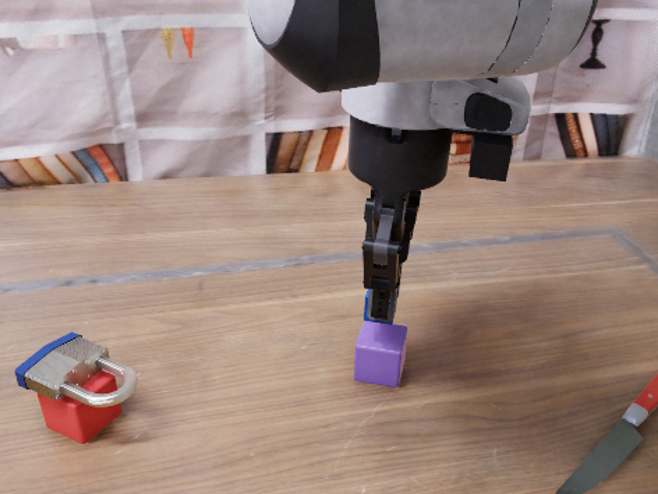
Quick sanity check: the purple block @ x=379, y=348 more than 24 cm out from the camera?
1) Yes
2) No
1) Yes
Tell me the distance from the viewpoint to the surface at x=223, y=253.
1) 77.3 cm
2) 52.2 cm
1) 77.3 cm
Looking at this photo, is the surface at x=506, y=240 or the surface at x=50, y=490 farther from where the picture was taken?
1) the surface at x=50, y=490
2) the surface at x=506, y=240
2) the surface at x=506, y=240
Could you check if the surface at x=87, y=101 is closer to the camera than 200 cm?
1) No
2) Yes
2) Yes
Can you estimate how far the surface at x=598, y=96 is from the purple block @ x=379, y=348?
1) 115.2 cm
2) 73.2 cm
2) 73.2 cm
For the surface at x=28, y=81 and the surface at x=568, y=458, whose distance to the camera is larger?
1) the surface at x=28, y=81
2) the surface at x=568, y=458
1) the surface at x=28, y=81
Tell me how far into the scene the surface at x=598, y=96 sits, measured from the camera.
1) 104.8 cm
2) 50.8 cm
1) 104.8 cm
